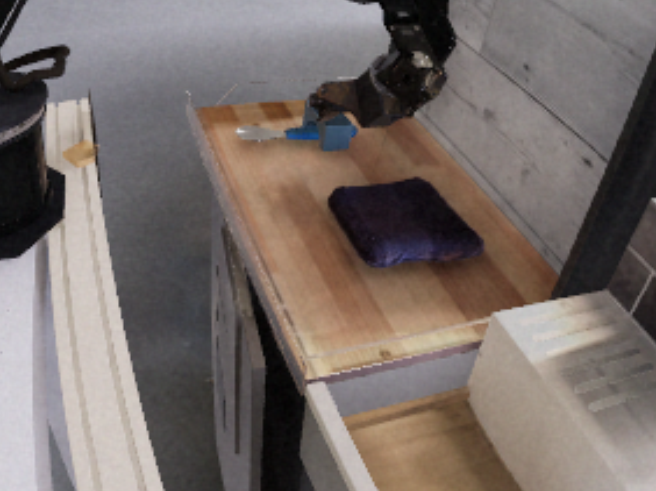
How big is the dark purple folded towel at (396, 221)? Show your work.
Real span ≈ 10.6 cm
Opposite edges: (339, 226), (460, 217)
Apparent span = √((460 − 339)² + (226 − 217)²) = 121 px
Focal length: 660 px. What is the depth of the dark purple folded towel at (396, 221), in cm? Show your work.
Depth = focal length × real span / apparent span = 660 × 10.6 / 121 = 57.8 cm
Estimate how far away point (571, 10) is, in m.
0.491
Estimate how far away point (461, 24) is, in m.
0.626
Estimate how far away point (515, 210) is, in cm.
61.2
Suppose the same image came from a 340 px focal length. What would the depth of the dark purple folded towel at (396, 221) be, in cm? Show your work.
Depth = focal length × real span / apparent span = 340 × 10.6 / 121 = 29.8 cm
